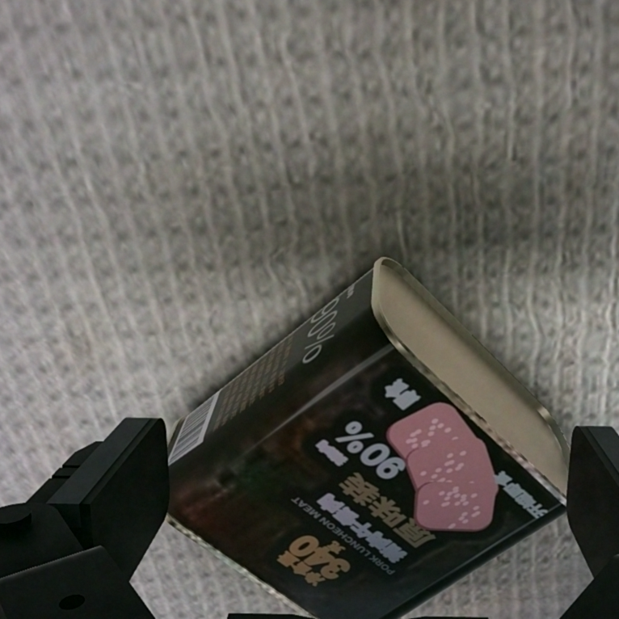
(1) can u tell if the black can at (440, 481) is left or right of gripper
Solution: right
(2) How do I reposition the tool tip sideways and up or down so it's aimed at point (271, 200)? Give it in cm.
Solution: 3 cm to the left; 5 cm up
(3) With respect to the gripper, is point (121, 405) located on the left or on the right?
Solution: left
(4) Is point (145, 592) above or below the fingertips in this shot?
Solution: below
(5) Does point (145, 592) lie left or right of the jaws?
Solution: left
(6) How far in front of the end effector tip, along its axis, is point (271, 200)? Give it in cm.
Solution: 7 cm
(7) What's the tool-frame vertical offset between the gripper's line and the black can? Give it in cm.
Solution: 3 cm down
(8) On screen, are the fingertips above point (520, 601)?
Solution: yes
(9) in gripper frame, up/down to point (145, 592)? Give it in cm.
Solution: 12 cm down
